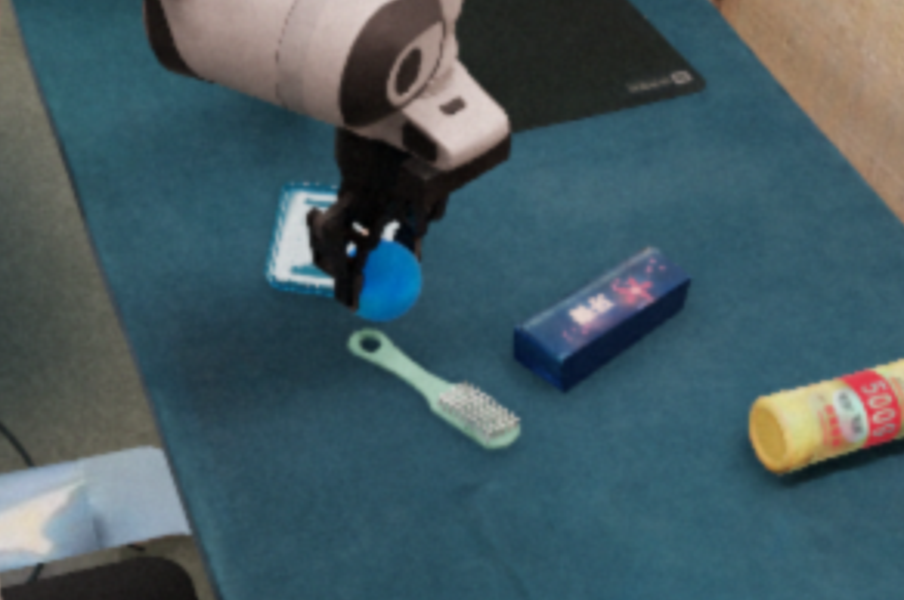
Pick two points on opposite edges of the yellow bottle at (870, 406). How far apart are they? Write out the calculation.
Physical size ≈ 5.6 cm
Edges: (861, 371), (880, 441)
Size in the image = √((880 - 861)² + (441 - 371)²) = 73 px
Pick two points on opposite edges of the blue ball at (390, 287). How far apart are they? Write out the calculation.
Physical size ≈ 5.9 cm
Edges: (385, 321), (397, 244)
Size in the image = √((397 - 385)² + (321 - 244)²) = 78 px
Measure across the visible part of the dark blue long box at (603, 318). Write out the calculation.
Physical size ≈ 6.1 cm
Edges: (581, 287), (624, 348)
Size in the image = √((624 - 581)² + (348 - 287)²) = 75 px
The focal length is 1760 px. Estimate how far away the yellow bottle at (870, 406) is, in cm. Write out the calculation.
Depth = focal length · physical size / size in the image = 1760 · 5.6 / 73 = 135.0 cm
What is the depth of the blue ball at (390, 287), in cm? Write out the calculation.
Depth = focal length · physical size / size in the image = 1760 · 5.9 / 78 = 133.1 cm
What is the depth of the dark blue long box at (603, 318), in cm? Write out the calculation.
Depth = focal length · physical size / size in the image = 1760 · 6.1 / 75 = 143.1 cm
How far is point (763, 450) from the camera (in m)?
1.36
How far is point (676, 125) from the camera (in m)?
1.69
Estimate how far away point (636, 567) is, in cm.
126.9
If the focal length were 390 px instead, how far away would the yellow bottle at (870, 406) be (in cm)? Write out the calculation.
Depth = focal length · physical size / size in the image = 390 · 5.6 / 73 = 29.9 cm
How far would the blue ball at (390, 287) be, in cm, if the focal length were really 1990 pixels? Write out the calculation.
Depth = focal length · physical size / size in the image = 1990 · 5.9 / 78 = 150.5 cm
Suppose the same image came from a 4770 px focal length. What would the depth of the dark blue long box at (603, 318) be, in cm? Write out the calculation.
Depth = focal length · physical size / size in the image = 4770 · 6.1 / 75 = 388.0 cm
